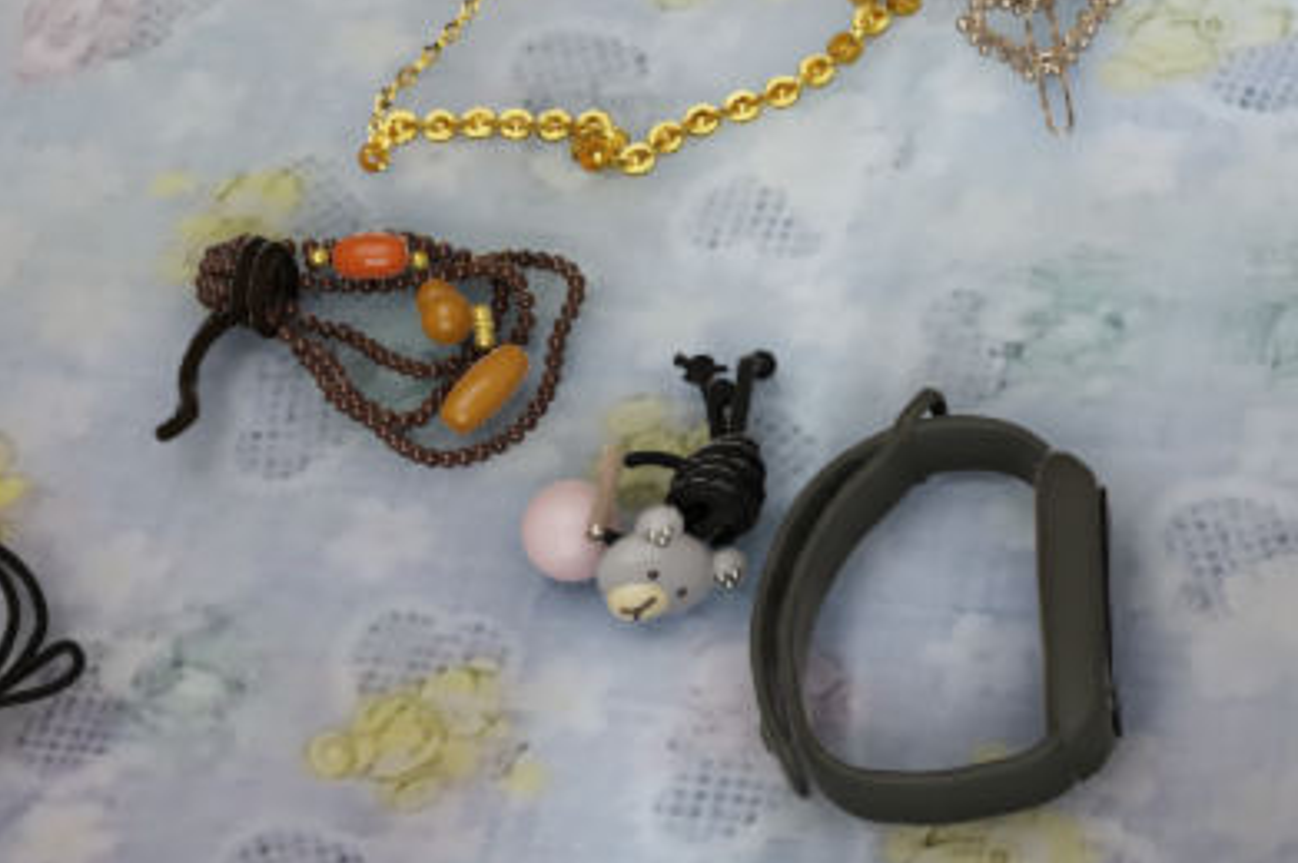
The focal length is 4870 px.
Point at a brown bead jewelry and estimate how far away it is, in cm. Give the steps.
Position in the image: (243, 287)
Endpoints: (199, 327), (563, 362)
Apparent span = √((563 - 199)² + (362 - 327)²) = 366 px
Actual span ≈ 6.0 cm
Distance from the camera = focal length · actual span / apparent span = 4870 · 6.0 / 366 = 79.8 cm
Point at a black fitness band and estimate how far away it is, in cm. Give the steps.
Position in the image: (808, 582)
Endpoints: (753, 607), (1117, 607)
Apparent span = 1117 - 753 = 364 px
Actual span ≈ 5.5 cm
Distance from the camera = focal length · actual span / apparent span = 4870 · 5.5 / 364 = 73.6 cm
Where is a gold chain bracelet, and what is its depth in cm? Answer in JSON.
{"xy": [848, 48], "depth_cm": 81.4}
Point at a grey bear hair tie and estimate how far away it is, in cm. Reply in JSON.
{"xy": [702, 502], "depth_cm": 75.4}
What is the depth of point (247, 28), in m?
0.849
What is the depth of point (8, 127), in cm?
84.7
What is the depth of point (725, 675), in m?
0.749
